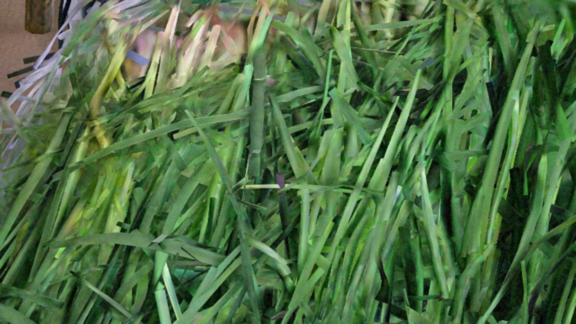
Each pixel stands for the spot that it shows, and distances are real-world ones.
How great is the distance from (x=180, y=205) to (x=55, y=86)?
0.116 meters

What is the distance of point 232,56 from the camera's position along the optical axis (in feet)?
2.390

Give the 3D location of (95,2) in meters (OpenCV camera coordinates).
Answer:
(-0.084, -0.069, 0.739)

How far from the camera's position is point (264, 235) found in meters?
0.611

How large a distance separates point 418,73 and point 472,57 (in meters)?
0.041

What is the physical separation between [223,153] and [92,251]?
0.064m

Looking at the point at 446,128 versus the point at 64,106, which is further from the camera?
the point at 64,106

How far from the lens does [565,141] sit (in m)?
0.609

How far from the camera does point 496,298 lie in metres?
0.555

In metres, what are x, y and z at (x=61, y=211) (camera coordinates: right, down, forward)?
(-0.088, 0.019, 0.657)

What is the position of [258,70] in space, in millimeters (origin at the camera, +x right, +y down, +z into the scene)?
(-11, -35, 657)

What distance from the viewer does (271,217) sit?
0.615 meters

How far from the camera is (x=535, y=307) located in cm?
56.5

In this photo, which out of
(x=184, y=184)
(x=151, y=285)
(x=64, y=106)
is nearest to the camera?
(x=151, y=285)

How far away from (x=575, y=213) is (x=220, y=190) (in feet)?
0.461

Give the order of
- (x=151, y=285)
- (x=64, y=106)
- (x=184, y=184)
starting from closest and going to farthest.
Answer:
(x=151, y=285) → (x=184, y=184) → (x=64, y=106)

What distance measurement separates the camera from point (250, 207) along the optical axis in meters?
0.626

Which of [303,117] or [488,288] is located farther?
[303,117]

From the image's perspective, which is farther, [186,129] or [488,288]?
[186,129]

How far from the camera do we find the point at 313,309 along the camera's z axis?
0.581m

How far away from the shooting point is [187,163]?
2.157ft

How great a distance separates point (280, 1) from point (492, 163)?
0.173m

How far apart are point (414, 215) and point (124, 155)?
133mm
